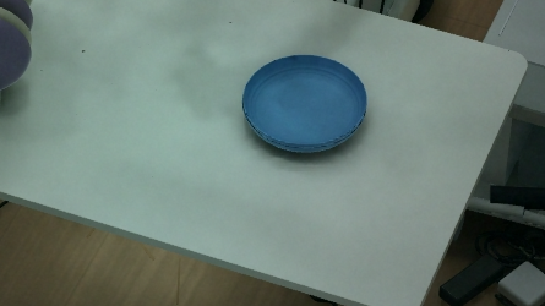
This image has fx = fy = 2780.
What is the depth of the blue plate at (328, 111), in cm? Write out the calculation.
True size ~ 20.0 cm
Edges: (242, 101), (367, 101)
Size in the image = 367 - 242 = 125 px
Distance = focal length * true size / size in the image = 2780 * 20.0 / 125 = 444.8 cm
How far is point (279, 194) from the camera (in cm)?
438.1
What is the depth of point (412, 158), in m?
4.428
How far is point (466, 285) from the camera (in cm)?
517.7
